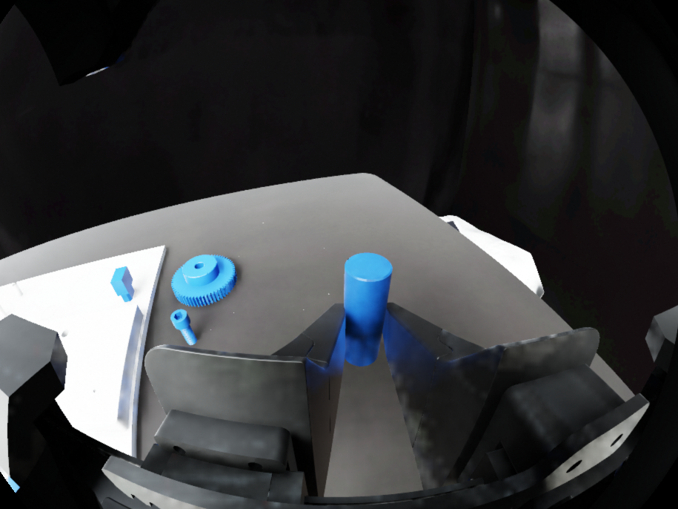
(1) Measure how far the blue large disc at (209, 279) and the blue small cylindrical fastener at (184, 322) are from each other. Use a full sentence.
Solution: Measured in 3D, the distance from the blue large disc at (209, 279) to the blue small cylindrical fastener at (184, 322) is 6.1cm.
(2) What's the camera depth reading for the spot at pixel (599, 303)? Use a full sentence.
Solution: In this image, the depth of the spot at pixel (599, 303) is roughly 53.6cm.
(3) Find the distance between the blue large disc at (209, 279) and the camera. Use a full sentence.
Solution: The z-distance from the camera to the blue large disc at (209, 279) is 21.9cm.
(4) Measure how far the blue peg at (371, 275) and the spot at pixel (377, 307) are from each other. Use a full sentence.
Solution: In the real scene, the blue peg at (371, 275) and the spot at pixel (377, 307) are separated by 1.3cm, point to point.
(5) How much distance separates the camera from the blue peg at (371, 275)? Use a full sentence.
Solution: From the lens, the blue peg at (371, 275) is about 8.8cm away.
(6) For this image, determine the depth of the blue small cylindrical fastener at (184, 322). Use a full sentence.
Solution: The camera's distance to the blue small cylindrical fastener at (184, 322) comes out to 16.3cm.
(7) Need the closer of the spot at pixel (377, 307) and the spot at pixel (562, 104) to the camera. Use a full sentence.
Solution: Between the spot at pixel (377, 307) and the spot at pixel (562, 104), the one more in the foreground is the spot at pixel (377, 307).
